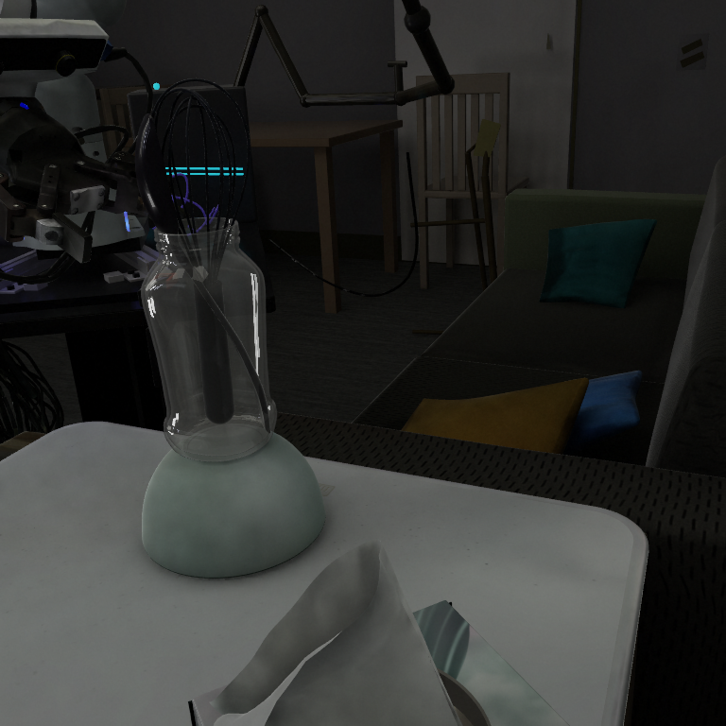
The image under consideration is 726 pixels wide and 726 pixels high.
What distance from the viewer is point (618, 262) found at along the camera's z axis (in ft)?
6.08

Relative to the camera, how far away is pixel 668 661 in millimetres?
742

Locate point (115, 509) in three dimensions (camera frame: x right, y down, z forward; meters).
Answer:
(-0.213, 0.126, 0.667)

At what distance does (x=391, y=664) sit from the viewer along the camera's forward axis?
0.25m

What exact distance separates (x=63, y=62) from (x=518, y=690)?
0.56 m

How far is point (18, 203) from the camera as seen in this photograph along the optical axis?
1.785 ft

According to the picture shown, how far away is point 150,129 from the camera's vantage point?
0.50 metres

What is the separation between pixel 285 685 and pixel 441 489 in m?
0.45

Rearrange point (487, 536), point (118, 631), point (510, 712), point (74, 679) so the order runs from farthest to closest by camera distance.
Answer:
point (487, 536), point (118, 631), point (74, 679), point (510, 712)

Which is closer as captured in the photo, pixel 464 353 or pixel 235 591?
pixel 235 591

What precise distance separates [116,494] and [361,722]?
1.586 ft

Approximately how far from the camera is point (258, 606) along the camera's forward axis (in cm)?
53.9

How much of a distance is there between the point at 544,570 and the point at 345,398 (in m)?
1.97

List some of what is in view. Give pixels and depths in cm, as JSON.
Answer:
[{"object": "black whisk", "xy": [167, 92], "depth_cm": 50.7}, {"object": "teal cushion", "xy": [579, 272], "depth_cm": 186.8}, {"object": "clear jar", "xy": [227, 364], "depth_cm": 54.9}, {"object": "green bowl", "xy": [260, 489], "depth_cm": 57.5}, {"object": "black spoon", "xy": [148, 143], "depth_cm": 50.6}]

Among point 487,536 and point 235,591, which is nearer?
point 235,591

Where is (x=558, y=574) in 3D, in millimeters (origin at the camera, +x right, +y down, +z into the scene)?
(140, 152, 556)

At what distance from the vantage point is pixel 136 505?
26.42 inches

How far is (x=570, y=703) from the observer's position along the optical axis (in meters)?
0.45
